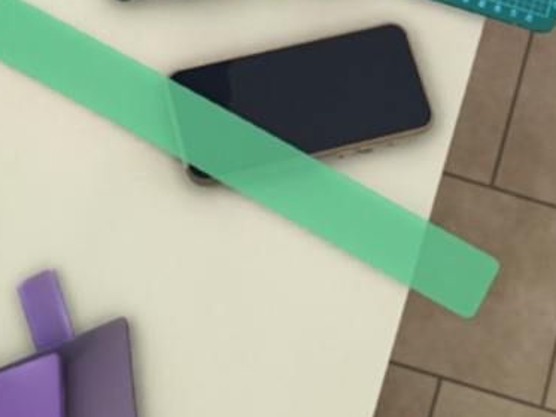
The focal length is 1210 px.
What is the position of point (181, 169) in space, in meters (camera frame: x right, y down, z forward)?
(-0.055, -0.023, 0.700)

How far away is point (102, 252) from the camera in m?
0.68

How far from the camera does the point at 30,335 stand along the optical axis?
0.67m

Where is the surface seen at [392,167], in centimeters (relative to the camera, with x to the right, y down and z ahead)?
(6.7, -2.4, 70.3)

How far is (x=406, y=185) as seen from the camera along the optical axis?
70.0 cm

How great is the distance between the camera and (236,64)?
709 millimetres

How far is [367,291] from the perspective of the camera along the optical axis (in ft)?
2.23

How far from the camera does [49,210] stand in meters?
0.69

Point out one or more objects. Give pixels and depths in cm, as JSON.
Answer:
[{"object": "green ruler", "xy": [388, 225], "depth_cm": 67.9}, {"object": "phone", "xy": [364, 94], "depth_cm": 70.6}]

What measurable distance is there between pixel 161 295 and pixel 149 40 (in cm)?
15.6

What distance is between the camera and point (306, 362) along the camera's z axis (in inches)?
26.27

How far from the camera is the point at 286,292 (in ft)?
2.23
